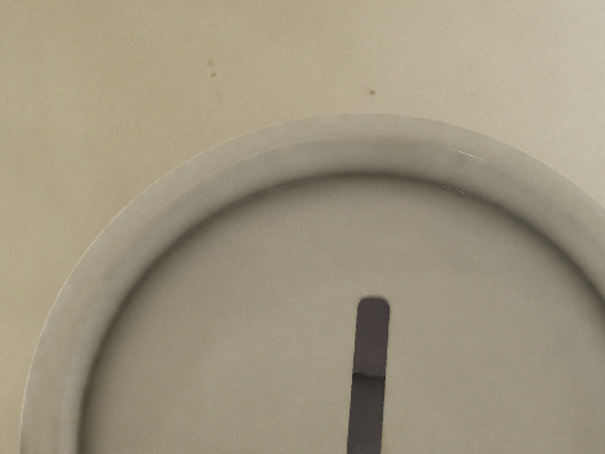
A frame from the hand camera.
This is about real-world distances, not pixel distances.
est. distance point (207, 267) to point (40, 235) = 12.1 cm
point (163, 328) to point (579, 4) straight line = 17.4 cm
lens-to-point (207, 267) distance = 11.7 cm
3D distance between point (373, 34) and point (65, 110) = 7.6 cm
point (40, 235) depth from viewpoint = 22.8 cm
point (373, 34) observed depth = 24.8 cm
point (163, 328) compared to point (579, 4), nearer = point (163, 328)
